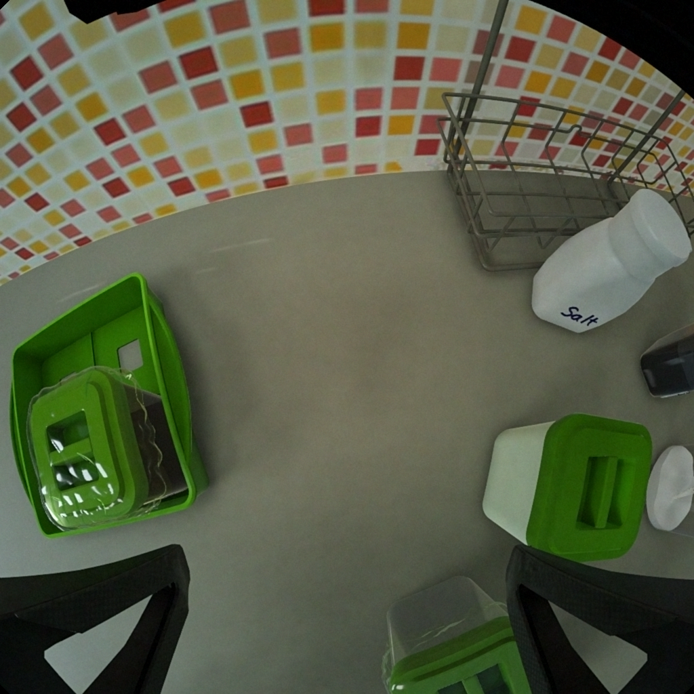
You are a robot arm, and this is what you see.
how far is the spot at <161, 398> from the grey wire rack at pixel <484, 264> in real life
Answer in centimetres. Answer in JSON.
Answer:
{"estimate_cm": 23.4}
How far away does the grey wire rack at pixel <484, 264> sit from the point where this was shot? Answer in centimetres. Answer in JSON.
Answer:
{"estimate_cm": 22.6}
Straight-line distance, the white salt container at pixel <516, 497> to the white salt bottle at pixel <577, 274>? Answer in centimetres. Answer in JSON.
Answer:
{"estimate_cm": 13.2}
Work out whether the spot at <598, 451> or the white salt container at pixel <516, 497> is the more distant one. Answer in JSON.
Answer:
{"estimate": "white salt container at pixel <516, 497>"}
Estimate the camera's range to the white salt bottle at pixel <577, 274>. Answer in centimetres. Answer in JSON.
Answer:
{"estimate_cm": 16.2}
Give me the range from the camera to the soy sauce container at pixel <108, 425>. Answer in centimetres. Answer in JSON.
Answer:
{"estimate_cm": 11.8}
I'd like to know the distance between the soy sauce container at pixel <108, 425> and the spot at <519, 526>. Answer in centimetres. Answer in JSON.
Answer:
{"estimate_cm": 19.6}
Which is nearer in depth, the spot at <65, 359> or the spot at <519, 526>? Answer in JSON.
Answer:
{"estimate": "spot at <519, 526>"}
